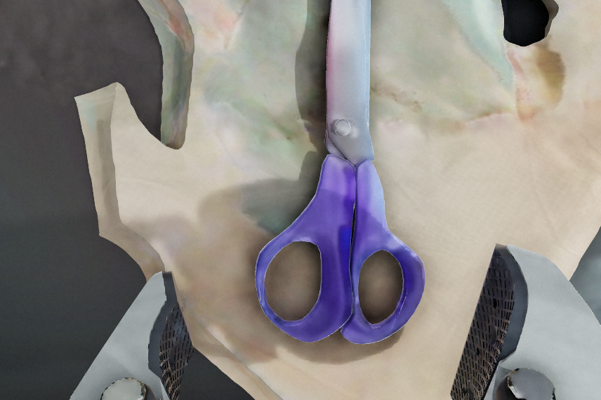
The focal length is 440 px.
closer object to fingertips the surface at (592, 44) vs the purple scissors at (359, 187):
the purple scissors at (359, 187)
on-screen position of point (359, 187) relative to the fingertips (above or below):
above
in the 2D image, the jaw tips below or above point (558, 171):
below
